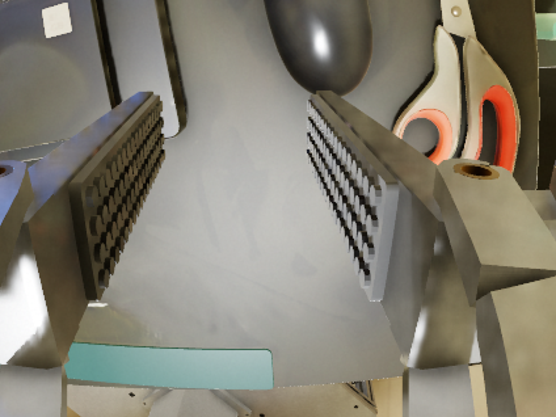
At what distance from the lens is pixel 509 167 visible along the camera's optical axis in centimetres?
28.3

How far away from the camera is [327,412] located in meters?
0.941

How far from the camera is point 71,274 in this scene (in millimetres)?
63

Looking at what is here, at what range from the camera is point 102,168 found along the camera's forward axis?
7.3 cm

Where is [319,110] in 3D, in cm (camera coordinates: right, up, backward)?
(1.1, 2.5, -11.7)

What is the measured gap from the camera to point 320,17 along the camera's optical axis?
234 mm

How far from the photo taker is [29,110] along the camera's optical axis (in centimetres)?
25.8

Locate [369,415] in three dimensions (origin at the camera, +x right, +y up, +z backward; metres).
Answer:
(0.202, -0.447, -0.941)

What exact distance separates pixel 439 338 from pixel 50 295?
0.166 ft

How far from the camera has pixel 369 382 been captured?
1048 millimetres

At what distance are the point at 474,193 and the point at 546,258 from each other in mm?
14

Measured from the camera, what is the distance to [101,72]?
0.249 m

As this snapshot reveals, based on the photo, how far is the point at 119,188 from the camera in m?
0.080

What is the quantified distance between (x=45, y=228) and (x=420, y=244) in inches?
1.85

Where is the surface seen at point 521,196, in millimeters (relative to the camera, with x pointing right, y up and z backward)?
(27, 1, -47)
